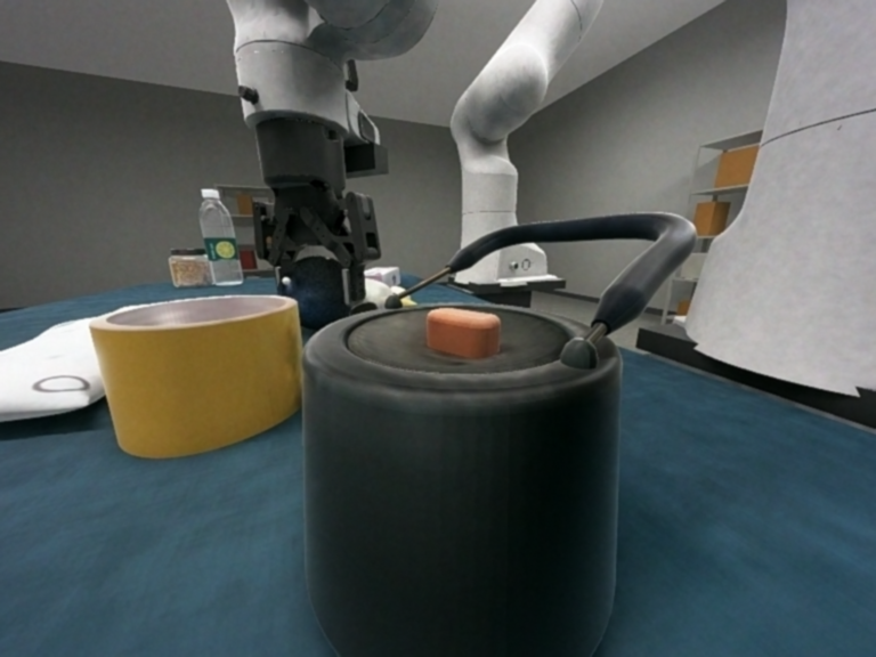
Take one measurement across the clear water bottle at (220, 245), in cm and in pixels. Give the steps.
True size ≈ 19.9 cm
Endpoints: (211, 197), (228, 285)
Size in the image = √((228 − 211)² + (285 − 197)²) = 90 px
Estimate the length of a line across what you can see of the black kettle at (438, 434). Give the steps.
True size ≈ 6.2 cm
Endpoints: (302, 434), (620, 434)
Size in the image = 620 − 302 = 318 px
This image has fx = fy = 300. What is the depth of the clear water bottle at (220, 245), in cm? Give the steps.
Depth = focal length × true size / size in the image = 300 × 19.9 / 90 = 66.3 cm
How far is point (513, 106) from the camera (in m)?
0.482
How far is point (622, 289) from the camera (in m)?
0.062
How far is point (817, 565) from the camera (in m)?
0.086
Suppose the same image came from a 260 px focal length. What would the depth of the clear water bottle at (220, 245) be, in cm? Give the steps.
Depth = focal length × true size / size in the image = 260 × 19.9 / 90 = 57.5 cm
